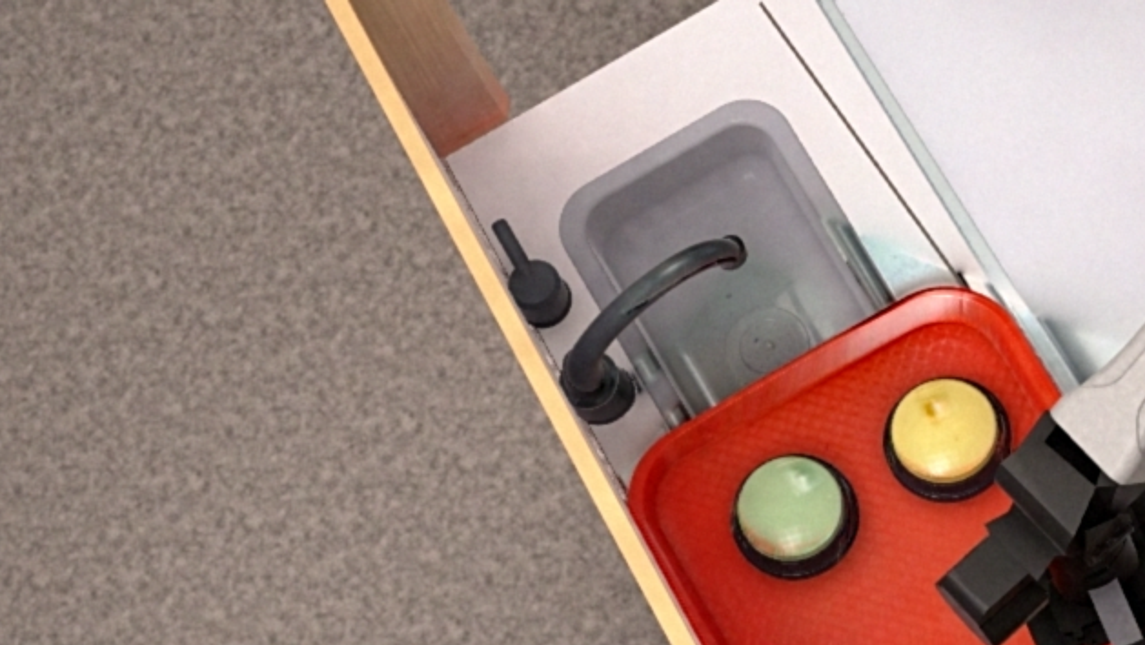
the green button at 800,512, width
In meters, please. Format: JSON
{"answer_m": 0.1}

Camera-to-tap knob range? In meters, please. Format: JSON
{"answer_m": 2.9}

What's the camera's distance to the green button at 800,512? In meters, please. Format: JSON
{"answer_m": 2.9}

